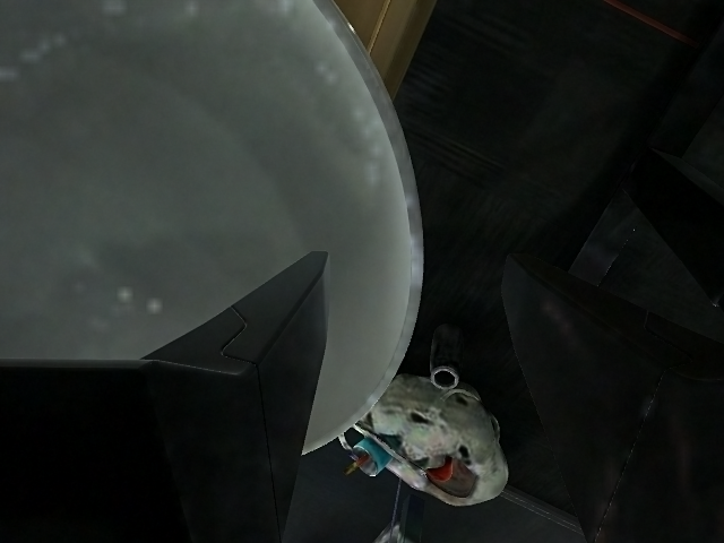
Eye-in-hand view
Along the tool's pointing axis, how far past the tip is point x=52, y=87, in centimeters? 8 cm
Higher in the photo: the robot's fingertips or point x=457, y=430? the robot's fingertips
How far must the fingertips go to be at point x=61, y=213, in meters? 0.15 m
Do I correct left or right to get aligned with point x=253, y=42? left
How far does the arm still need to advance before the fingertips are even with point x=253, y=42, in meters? 0.07 m
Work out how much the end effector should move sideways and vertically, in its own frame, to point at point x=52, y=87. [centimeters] left by 12 cm; up by 3 cm
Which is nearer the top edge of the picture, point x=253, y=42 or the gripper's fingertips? point x=253, y=42
